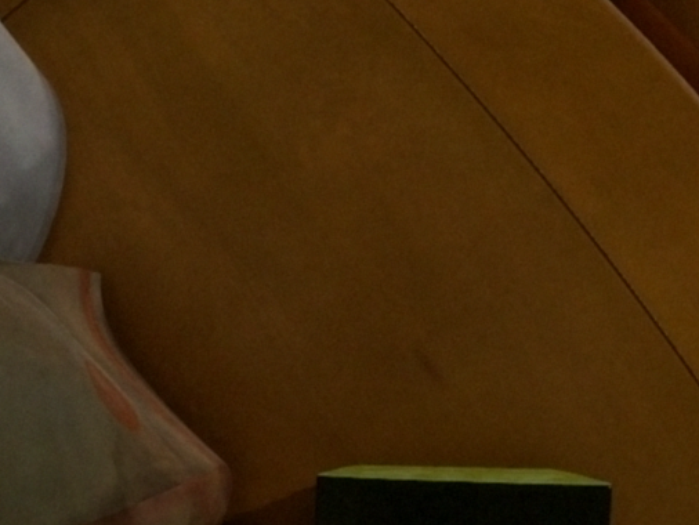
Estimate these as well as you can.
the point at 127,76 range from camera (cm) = 27.2
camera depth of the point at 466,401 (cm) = 21.0
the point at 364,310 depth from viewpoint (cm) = 22.5
